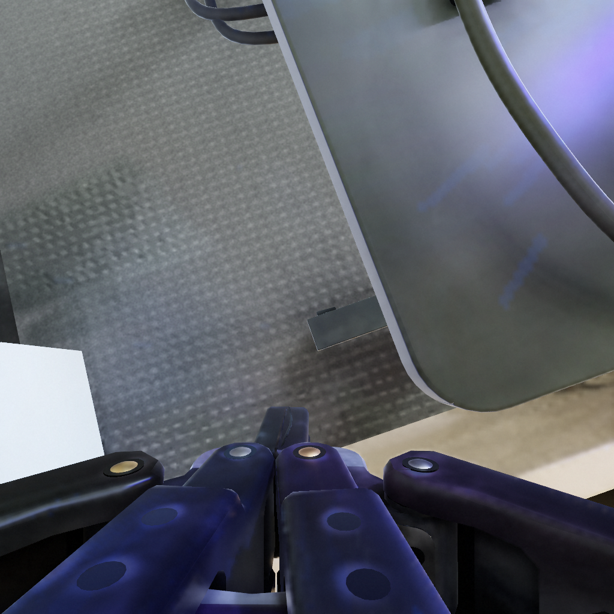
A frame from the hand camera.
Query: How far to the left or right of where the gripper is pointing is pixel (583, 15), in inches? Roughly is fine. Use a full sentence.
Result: Compared with the fingertips, pixel (583, 15) sits off to the side by 4 in right.
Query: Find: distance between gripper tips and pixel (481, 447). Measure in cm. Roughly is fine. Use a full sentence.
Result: From the fingertips, the distance to pixel (481, 447) comes to 9 cm.
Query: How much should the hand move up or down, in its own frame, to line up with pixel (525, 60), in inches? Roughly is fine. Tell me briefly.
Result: It's 5 in up.
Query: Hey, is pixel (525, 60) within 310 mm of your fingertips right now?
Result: Yep.
